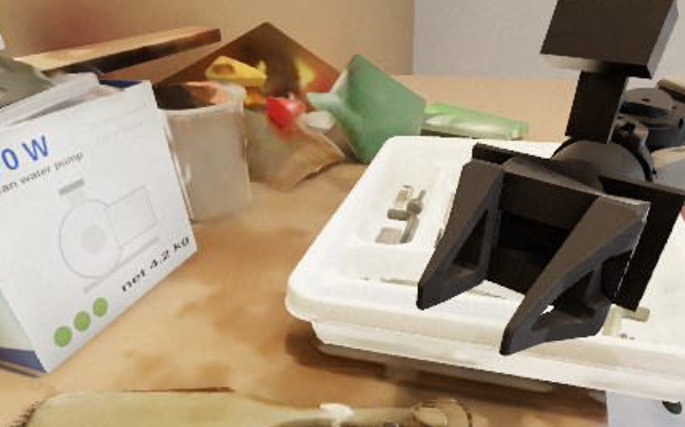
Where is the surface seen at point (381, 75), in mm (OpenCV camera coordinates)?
(61, -199, 802)

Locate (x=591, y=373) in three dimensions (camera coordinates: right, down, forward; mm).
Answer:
(173, 116, 312)

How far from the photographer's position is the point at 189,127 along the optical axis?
529 mm

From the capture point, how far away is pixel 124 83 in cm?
47.7

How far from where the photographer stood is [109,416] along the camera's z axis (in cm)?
27.5

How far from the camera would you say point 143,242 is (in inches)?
18.33

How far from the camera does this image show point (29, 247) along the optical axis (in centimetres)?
35.7

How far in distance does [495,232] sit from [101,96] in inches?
13.30

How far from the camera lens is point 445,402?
32.3cm

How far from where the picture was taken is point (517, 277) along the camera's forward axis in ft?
0.821

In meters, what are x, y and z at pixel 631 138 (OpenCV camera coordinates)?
(0.159, -0.036, 0.271)

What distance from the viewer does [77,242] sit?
396 mm

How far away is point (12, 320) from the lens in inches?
13.75

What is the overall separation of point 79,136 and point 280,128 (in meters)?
0.337
